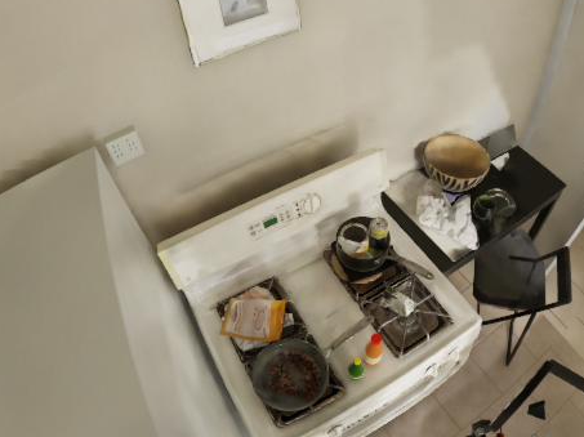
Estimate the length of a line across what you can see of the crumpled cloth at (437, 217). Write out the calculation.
Real size ≈ 24.3 cm
Endpoints: (417, 215), (473, 221)
Size in pixels = √((473 − 417)² + (221 − 215)²) = 56 px
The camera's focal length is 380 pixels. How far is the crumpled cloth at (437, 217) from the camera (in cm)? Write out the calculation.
Distance from the camera = focal length × real size ÷ size in pixels = 380 × 24.3 ÷ 56 = 164.9 cm
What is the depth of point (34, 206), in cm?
65.4
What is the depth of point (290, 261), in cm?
127.9
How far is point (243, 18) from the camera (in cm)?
88.3
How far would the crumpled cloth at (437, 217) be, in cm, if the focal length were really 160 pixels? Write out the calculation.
Distance from the camera = focal length × real size ÷ size in pixels = 160 × 24.3 ÷ 56 = 69.4 cm
